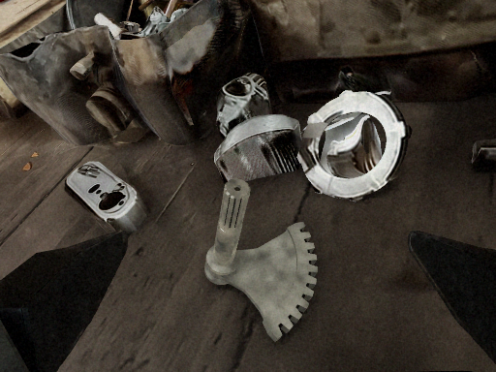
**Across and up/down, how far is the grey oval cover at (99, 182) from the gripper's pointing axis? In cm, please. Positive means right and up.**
[-17.9, -5.2]

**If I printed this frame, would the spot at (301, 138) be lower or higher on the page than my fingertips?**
higher

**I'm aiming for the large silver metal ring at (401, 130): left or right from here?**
right

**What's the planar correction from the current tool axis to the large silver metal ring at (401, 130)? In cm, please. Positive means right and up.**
[12.4, 1.8]

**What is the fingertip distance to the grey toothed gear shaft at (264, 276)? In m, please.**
0.163

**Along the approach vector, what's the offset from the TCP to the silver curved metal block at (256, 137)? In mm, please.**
229

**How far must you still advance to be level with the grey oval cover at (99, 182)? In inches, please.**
11.1

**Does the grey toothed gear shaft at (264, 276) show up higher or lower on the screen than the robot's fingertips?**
lower

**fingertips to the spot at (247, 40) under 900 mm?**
yep

